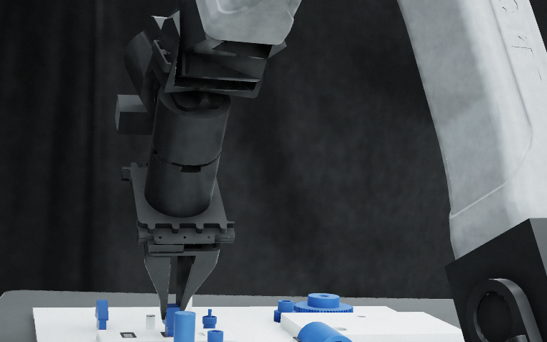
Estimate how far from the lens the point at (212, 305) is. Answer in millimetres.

1144

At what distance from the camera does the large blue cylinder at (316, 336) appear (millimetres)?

805

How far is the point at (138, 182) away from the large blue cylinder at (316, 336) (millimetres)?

200

